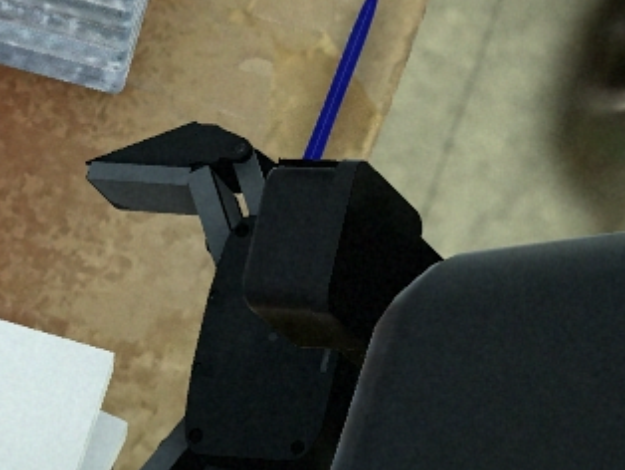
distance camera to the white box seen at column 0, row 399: 113.4 cm
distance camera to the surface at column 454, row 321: 56.8 cm
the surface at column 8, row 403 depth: 113.4 cm
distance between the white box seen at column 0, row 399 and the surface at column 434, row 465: 59.7 cm
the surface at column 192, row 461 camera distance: 101.8 cm
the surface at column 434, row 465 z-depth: 55.2 cm
